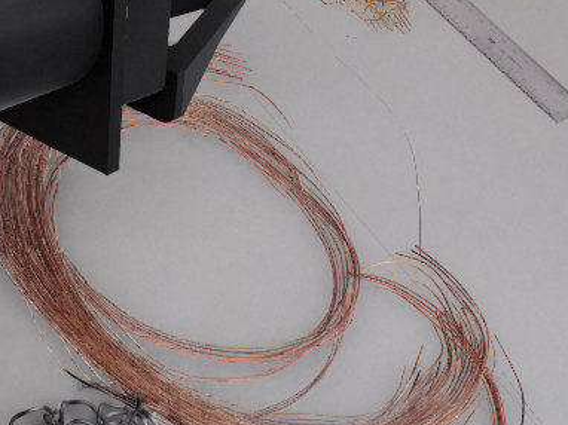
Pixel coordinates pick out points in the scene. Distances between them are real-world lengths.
Calculate the distance from pixel [338, 229] to pixel [475, 176]. Answer: 118 mm
From the camera's point of view, which is nearer: pixel [116, 266] or pixel [475, 176]? Answer: pixel [116, 266]
How far does pixel [26, 376] lie from the point of view of this shot? Answer: 480 mm
